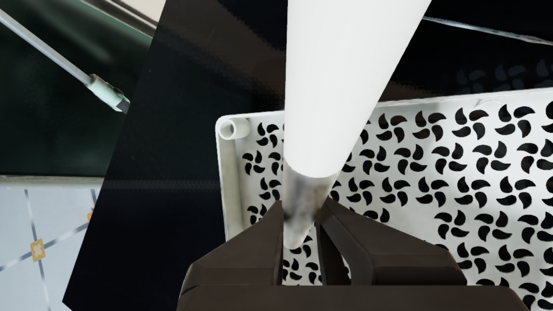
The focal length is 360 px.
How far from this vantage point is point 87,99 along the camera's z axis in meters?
0.91

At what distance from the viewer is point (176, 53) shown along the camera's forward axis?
1.472ft

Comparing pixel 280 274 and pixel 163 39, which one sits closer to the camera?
pixel 280 274

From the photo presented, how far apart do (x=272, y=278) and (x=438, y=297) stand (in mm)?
34

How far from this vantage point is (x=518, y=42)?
30.2cm

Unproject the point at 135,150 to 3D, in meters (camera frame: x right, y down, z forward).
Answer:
(-0.182, -0.007, 0.464)

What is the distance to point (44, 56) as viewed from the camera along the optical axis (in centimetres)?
79.0

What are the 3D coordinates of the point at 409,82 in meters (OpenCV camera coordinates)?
(0.123, -0.068, 0.334)

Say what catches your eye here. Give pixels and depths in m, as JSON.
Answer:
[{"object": "white perforated tray", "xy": [415, 222], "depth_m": 0.297}, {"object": "mop", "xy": [99, 90], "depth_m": 0.753}]

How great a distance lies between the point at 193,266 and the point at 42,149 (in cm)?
92.7

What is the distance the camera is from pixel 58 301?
1688 millimetres

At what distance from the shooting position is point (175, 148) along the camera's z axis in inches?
17.25

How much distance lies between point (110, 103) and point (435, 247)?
0.82m

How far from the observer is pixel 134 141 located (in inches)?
18.34

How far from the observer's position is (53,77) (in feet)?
2.69

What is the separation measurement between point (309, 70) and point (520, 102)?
0.901 feet

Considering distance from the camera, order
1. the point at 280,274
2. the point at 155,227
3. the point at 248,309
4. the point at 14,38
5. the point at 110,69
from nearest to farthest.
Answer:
the point at 248,309, the point at 280,274, the point at 155,227, the point at 14,38, the point at 110,69

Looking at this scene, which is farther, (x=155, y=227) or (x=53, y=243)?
(x=53, y=243)
